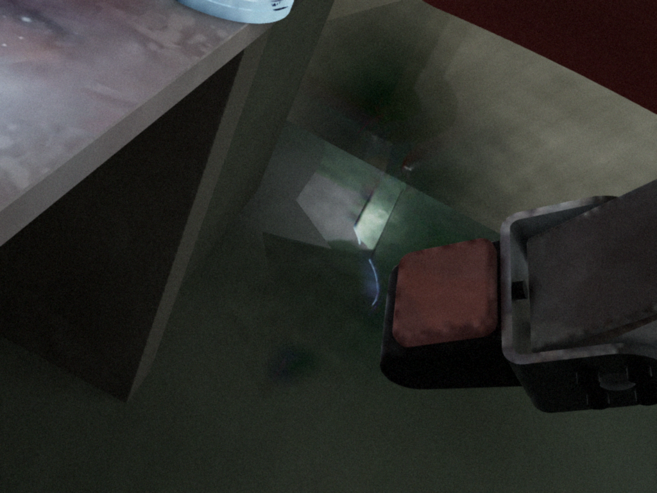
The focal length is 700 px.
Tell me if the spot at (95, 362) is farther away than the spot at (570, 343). yes
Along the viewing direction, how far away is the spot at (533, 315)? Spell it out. one hundred thirty-one millimetres
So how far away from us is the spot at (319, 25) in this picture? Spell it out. one thousand five hundred eighty-nine millimetres
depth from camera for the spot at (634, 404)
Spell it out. one hundred twenty-eight millimetres
